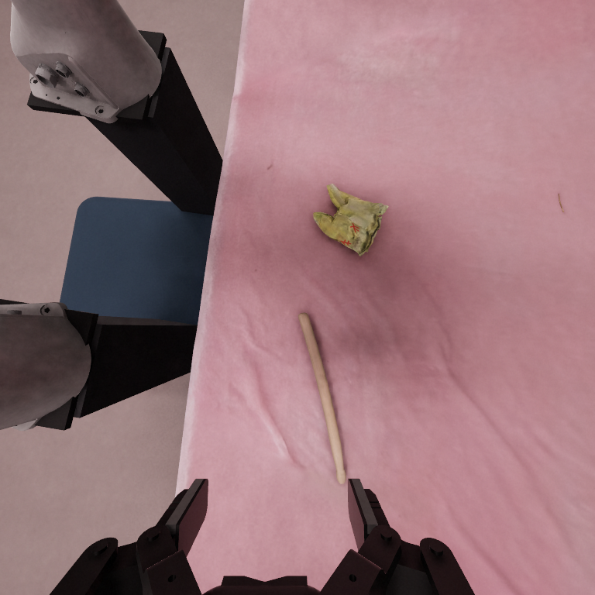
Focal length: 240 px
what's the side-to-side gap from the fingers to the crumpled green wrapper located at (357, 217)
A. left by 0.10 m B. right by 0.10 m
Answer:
B
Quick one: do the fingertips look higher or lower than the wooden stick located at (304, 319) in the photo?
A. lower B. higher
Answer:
A
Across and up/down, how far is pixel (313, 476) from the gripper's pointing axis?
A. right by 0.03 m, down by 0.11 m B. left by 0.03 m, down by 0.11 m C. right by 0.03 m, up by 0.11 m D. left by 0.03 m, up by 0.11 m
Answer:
A
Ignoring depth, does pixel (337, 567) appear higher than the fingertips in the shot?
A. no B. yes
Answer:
A
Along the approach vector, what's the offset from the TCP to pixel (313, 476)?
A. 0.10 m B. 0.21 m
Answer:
B
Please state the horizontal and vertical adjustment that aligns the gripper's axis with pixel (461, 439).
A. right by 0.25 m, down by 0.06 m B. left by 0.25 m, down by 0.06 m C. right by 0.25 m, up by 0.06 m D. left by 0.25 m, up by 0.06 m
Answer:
A
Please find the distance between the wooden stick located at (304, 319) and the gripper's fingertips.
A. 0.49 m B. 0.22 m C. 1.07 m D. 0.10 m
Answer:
B
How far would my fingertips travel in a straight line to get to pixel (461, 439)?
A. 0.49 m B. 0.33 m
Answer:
B
